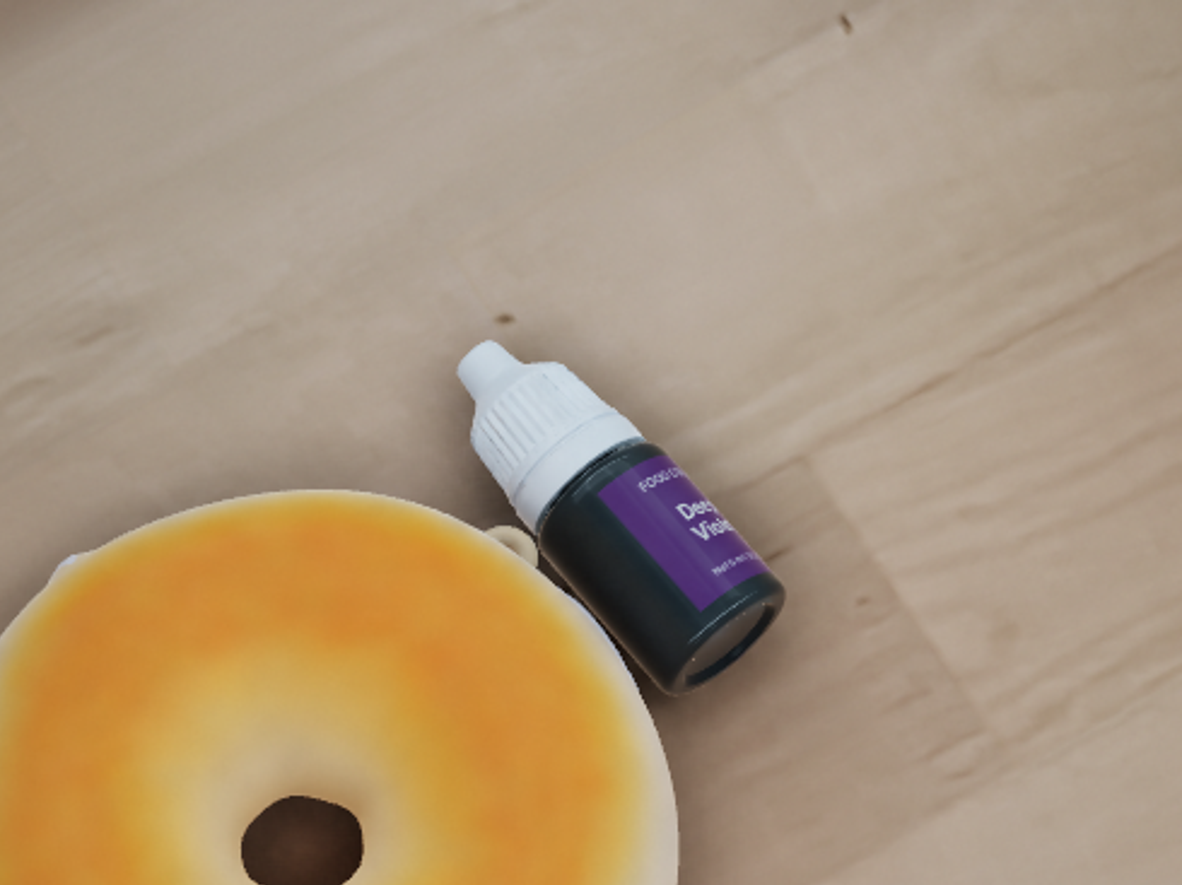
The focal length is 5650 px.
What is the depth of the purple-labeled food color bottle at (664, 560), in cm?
64.0
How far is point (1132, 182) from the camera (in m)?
0.688
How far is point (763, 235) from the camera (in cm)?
68.4
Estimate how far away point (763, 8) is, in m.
0.694
